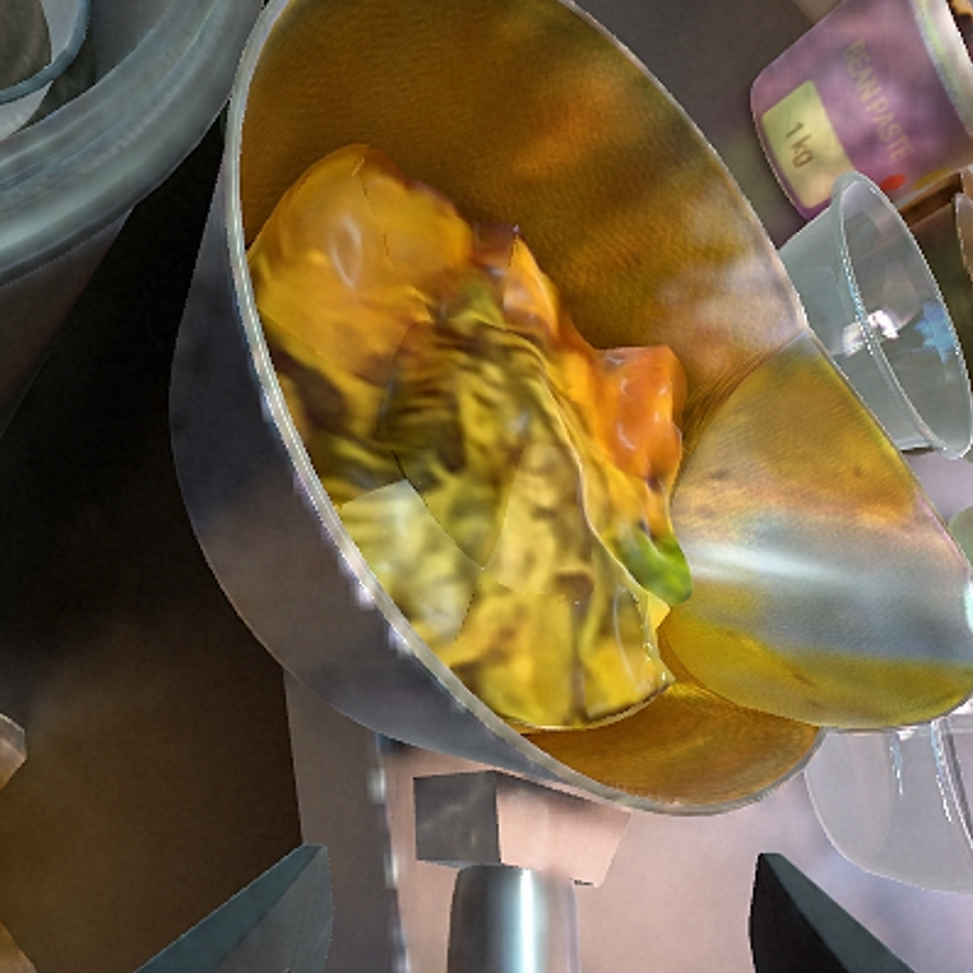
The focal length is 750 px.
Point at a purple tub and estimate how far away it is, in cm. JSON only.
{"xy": [839, 84], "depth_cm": 50.1}
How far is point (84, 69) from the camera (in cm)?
29.1
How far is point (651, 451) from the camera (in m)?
0.28
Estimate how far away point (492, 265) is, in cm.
25.0
